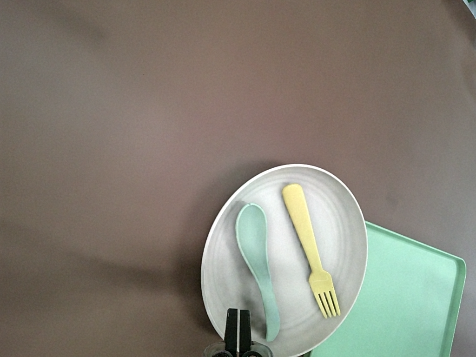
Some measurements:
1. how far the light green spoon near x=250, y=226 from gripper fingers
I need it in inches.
~3.3 inches
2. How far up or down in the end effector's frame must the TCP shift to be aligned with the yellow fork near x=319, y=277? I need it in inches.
0.5 inches down
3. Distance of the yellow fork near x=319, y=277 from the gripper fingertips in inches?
~5.1 inches
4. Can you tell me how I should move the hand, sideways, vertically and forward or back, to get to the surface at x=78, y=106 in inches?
4.9 inches to the left, 6.3 inches up, 0.6 inches forward
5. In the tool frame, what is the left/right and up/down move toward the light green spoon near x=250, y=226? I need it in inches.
0.5 inches to the right, 2.0 inches up
